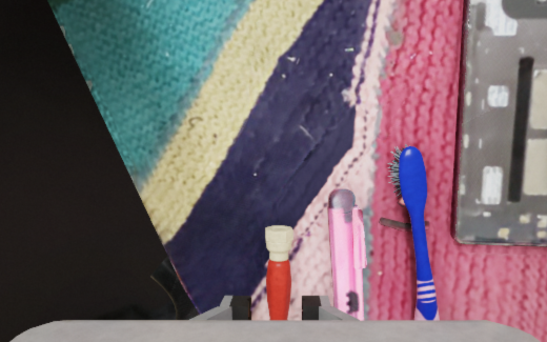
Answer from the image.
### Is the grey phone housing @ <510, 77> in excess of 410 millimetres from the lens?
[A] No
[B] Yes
A

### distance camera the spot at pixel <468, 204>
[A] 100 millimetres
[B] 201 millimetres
B

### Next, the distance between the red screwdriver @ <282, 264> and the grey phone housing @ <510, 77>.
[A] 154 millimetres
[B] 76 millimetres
A

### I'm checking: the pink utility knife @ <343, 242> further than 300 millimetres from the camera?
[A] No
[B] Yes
A

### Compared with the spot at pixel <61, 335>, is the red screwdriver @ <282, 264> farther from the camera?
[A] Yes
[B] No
A

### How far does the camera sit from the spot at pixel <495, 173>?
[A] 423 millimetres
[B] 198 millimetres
B

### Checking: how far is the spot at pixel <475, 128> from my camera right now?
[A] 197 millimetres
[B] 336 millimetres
A

